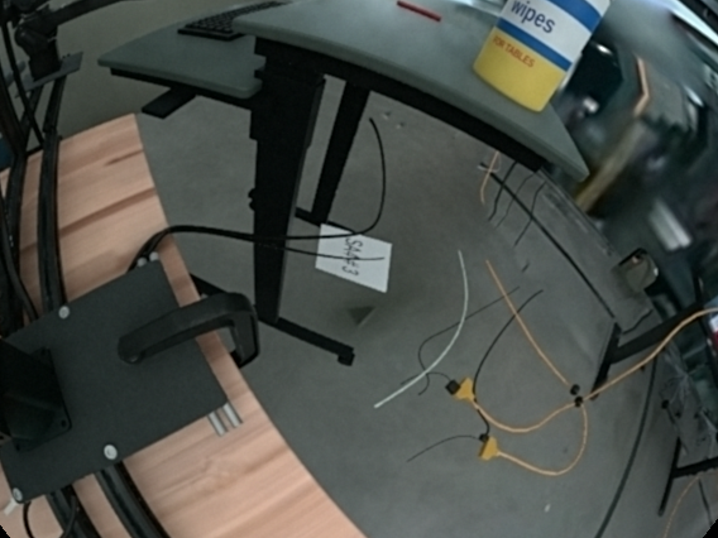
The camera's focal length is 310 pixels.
distance from the wipes canister at (529, 54) to the dark grey furniture at (392, 59) is roughly 6.8 inches
Measured point to point, the point at (100, 481) and the point at (51, 99) are 21.5 inches apart.
Seen from the camera, the point at (100, 481) lies at a depth of 4.5 inches.
From the look of it, the wipes canister at (529, 54) is 10.3 inches from the camera.
From the lens, the point at (263, 495) is about 6.5 inches away.
Looking through the camera, the dark grey furniture at (392, 59) is about 10.3 inches away.
